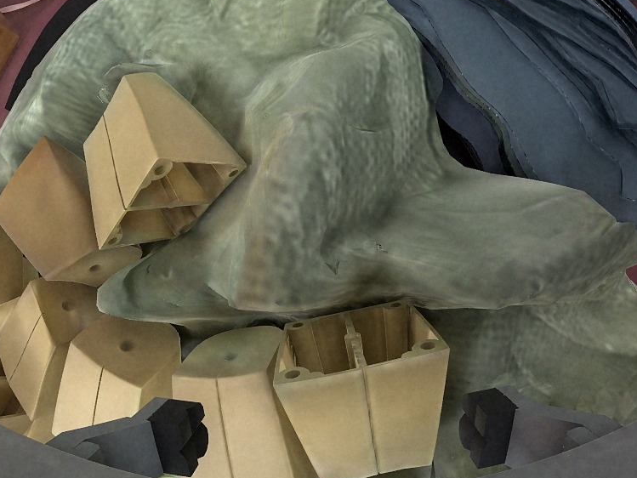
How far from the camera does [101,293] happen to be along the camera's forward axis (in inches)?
4.15

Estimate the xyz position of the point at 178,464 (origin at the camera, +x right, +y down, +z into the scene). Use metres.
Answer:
(-0.037, 0.060, 0.070)

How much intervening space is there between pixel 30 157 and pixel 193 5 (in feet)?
0.378

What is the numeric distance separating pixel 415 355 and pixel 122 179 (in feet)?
0.396

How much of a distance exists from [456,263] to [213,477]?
123 mm

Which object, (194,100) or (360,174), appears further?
(194,100)

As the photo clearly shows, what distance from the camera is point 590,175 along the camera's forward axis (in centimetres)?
12.1

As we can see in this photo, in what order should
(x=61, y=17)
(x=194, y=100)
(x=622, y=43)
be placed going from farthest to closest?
(x=61, y=17)
(x=194, y=100)
(x=622, y=43)

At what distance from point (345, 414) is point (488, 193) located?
0.280 feet

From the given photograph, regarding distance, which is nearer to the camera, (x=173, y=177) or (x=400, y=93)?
(x=400, y=93)

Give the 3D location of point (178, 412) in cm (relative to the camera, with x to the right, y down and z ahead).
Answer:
(-3.8, 4.7, 7.7)

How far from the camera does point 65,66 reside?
11.9 centimetres

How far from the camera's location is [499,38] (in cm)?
11.5

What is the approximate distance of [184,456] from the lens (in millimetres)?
70

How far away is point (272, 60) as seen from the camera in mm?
140

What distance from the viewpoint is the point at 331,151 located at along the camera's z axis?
0.291 ft

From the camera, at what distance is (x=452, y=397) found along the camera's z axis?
0.448 feet

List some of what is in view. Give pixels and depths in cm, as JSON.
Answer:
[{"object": "tapered hollow block", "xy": [144, 134], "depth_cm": 10.6}, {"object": "beige tapered block", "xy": [373, 369], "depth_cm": 9.5}]
